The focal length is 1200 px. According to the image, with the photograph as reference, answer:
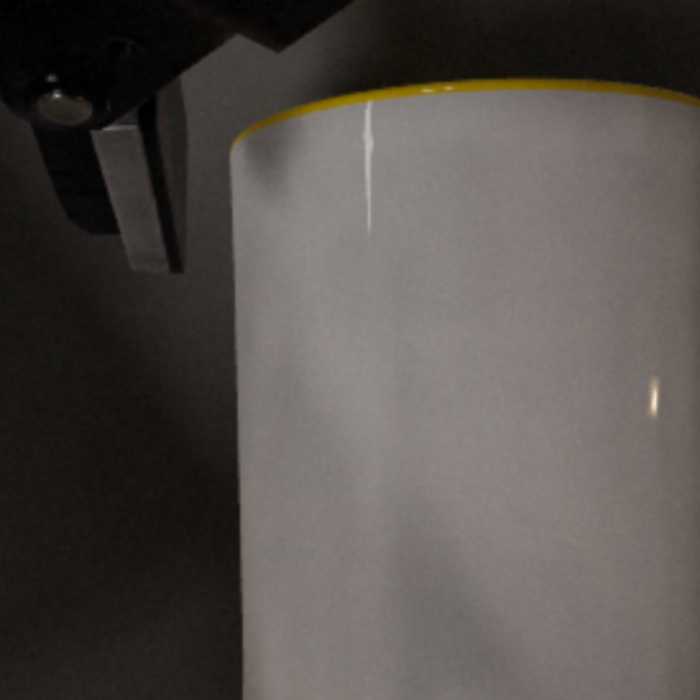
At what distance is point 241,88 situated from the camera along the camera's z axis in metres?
0.237

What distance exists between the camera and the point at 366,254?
167 millimetres

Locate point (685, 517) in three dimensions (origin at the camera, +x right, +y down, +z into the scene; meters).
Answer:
(0.048, 0.024, 0.170)

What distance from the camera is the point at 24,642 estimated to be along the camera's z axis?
222 mm

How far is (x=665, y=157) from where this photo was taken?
0.169 m

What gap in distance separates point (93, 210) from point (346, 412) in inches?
1.84

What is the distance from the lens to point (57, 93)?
105 millimetres

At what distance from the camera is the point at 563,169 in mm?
163

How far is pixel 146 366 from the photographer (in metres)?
0.230

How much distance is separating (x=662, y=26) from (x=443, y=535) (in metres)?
0.143

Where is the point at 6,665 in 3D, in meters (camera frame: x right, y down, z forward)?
(-0.065, 0.060, 0.221)

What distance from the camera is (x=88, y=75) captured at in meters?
0.104

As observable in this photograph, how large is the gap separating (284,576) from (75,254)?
85 mm

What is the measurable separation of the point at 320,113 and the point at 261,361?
0.037 m
